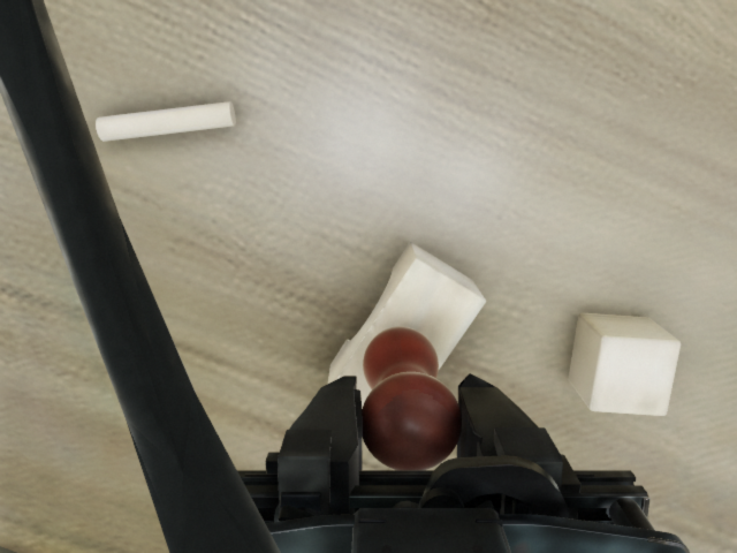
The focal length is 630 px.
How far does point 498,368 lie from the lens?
0.841ft

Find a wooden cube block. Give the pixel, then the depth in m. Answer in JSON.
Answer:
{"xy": [641, 364], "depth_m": 0.225}

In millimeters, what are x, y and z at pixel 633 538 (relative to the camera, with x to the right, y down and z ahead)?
(51, 50, 120)

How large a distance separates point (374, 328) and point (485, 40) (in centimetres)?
11.1

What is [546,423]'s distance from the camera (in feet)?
0.861

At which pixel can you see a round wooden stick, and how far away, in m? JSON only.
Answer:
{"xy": [215, 113], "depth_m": 0.224}

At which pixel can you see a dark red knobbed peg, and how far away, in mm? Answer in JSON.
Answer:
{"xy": [415, 414], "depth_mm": 162}

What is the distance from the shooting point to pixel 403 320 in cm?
22.0

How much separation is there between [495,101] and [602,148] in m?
0.044

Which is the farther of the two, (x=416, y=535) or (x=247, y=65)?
(x=247, y=65)

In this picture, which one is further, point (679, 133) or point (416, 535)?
point (679, 133)

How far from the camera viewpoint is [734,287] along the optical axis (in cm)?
24.9

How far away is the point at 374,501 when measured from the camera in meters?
0.138

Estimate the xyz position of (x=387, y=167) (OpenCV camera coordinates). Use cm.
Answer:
(0.7, -4.1, 23.7)

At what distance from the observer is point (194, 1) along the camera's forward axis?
0.730 feet

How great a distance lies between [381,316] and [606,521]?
0.102 m

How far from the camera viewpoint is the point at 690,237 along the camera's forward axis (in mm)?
244

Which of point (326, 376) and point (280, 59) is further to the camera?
point (326, 376)

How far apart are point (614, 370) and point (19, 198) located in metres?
0.230

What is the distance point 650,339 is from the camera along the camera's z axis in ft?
0.732
